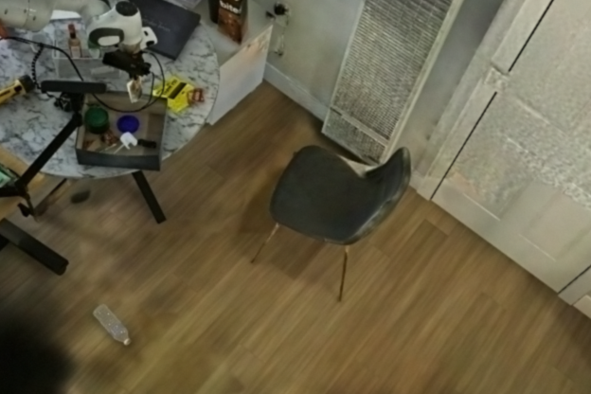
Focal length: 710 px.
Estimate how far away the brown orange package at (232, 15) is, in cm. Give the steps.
Actual span ≈ 13.2 cm
Endpoints: (219, 15), (247, 15)
Apparent span = 247 - 219 = 28 px
Distance = focal length * actual span / apparent span = 710 * 13.2 / 28 = 334.7 cm
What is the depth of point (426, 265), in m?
3.603
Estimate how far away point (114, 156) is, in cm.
264.4
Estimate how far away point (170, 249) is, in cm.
339.0
